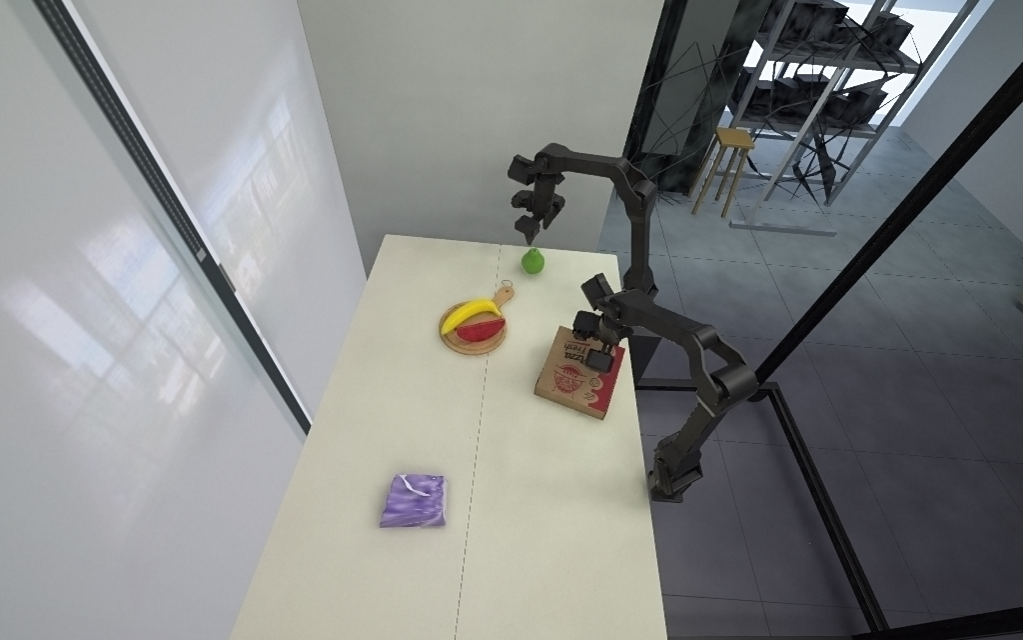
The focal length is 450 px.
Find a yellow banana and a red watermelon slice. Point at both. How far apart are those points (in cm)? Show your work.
Yellow banana: at (475, 305), depth ≈ 125.3 cm
Red watermelon slice: at (471, 333), depth ≈ 118.3 cm
Gap in the image plane ≈ 7.6 cm
Depth gap = 125.3 − 118.3 = 7.0 cm
Distance = √(gap in the image plane² + depth gap²) = √(7.6² + 7.0²) = 10.3 cm
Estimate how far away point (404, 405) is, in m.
1.091
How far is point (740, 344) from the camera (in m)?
2.313
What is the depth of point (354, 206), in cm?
176.2
